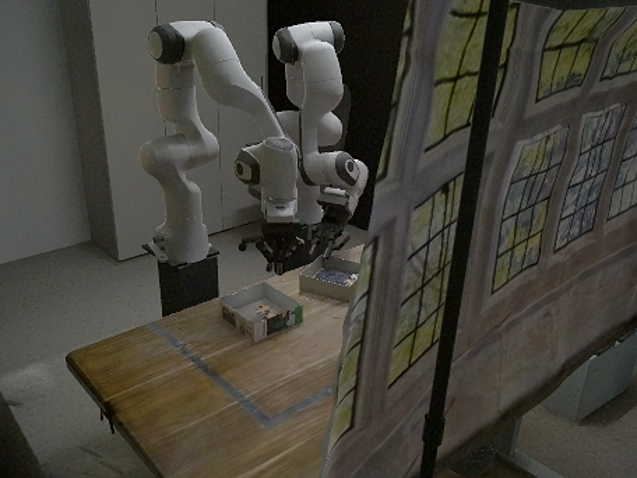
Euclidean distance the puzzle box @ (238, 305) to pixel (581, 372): 5 feet
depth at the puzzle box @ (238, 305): 5 feet
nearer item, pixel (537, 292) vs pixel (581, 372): pixel (537, 292)
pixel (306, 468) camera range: 3 feet
